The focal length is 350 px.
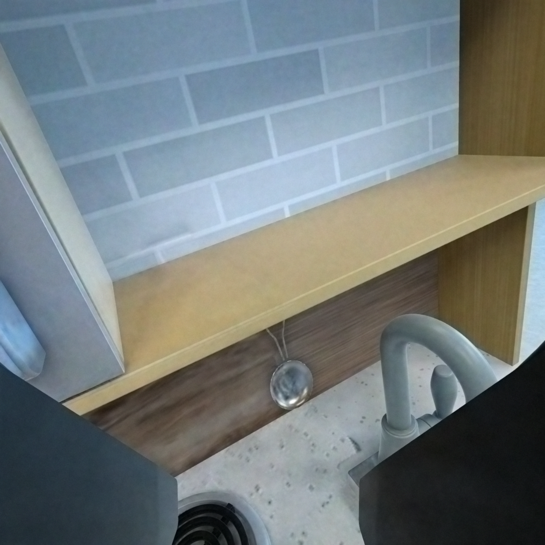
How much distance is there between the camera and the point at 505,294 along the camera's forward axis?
38.8 centimetres

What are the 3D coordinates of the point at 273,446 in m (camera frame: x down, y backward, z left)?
(0.191, -0.389, -0.002)

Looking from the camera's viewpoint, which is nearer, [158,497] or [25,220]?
[158,497]

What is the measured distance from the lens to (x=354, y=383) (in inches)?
17.47

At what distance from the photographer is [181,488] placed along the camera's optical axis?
36.8cm

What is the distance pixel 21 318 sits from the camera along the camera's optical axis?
13.0cm

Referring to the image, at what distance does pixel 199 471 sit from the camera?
381 millimetres

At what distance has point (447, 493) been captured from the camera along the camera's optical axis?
0.044 meters

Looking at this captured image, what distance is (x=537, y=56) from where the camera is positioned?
282 millimetres

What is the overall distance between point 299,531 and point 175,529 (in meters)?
0.284

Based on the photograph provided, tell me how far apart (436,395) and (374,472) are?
0.273 metres

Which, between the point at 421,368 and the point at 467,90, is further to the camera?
the point at 421,368

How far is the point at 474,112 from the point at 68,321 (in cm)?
38.6

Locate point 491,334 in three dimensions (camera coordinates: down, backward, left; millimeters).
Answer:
(75, -425, -263)

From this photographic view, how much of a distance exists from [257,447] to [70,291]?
1.056ft

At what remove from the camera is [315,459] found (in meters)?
0.364

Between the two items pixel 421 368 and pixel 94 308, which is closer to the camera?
pixel 94 308
